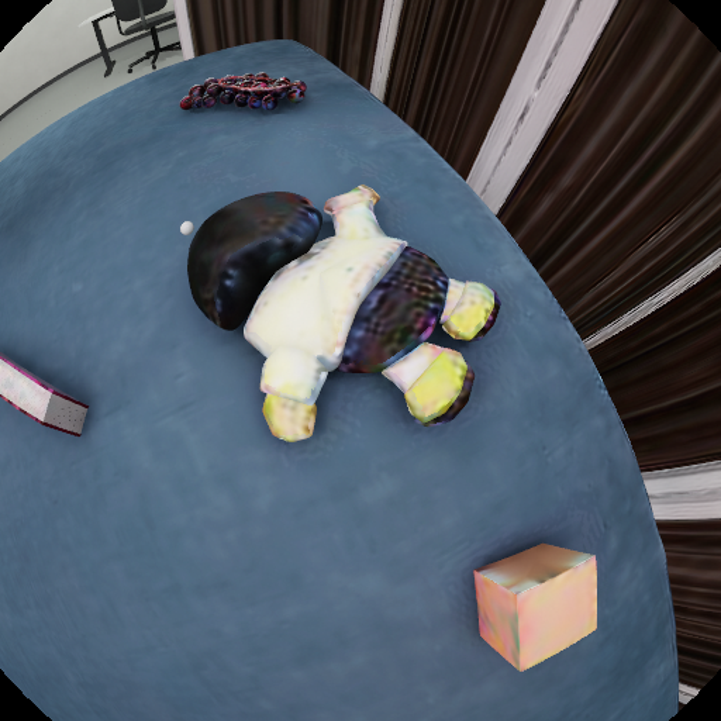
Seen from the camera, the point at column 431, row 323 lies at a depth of 16.7 cm.
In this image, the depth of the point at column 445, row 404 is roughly 15.4 cm.
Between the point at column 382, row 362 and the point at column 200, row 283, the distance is 10.2 cm.
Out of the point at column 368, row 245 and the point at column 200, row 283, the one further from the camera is the point at column 368, row 245.
